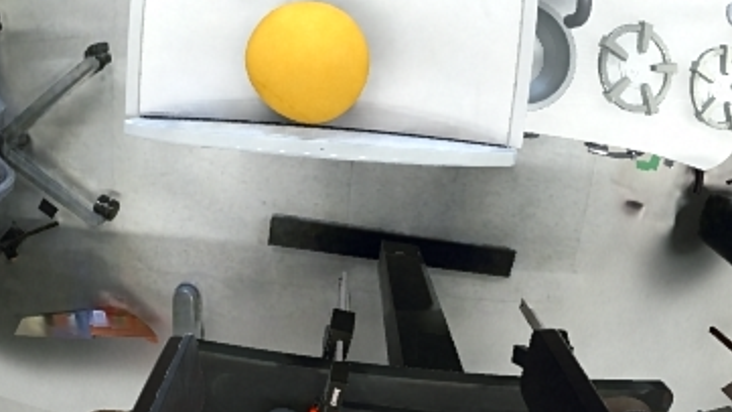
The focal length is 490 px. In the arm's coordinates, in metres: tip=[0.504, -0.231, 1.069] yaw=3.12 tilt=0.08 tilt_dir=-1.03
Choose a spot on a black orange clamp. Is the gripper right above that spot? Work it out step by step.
Black orange clamp: pixel (339, 321)
Spot straight below the gripper: (359, 111)
Error right in the image: about -0.019 m
Error up in the image: about -0.175 m
Image right, in the arm's axes = (cos(yaw), sin(yaw)) = (cos(3.12), sin(3.12)) = (-1.000, 0.022)
Image up, in the arm's axes = (-sin(yaw), cos(yaw)) = (-0.022, -1.000)
Move = error right * image right + error up * image up = -0.019 * (-1.000, 0.022) + (-0.175) * (-0.022, -1.000) = (0.023, 0.175) m
Goal = tip + move = (0.504, -0.231) + (0.023, 0.175) = (0.527, -0.056) m
Length of the move = sqrt(0.023^2 + 0.175^2) = 0.177 m
Lined up (within 0.02 m)? 0.177 >= 0.02, so no
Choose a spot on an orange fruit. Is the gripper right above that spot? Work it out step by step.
Orange fruit: pixel (317, 82)
Spot straight below the gripper: (359, 111)
Error right in the image: about -0.022 m
Error up in the image: about 0.069 m
Image right, in the arm's axes = (cos(yaw), sin(yaw)) = (cos(3.12), sin(3.12)) = (-1.000, 0.022)
Image up, in the arm's axes = (-sin(yaw), cos(yaw)) = (-0.022, -1.000)
Move = error right * image right + error up * image up = -0.022 * (-1.000, 0.022) + 0.069 * (-0.022, -1.000) = (0.020, -0.069) m
Goal = tip + move = (0.504, -0.231) + (0.020, -0.069) = (0.524, -0.300) m
Length of the move = sqrt(0.020^2 + (-0.069)^2) = 0.072 m
Lined up (within 0.02 m)? 0.072 >= 0.02, so no
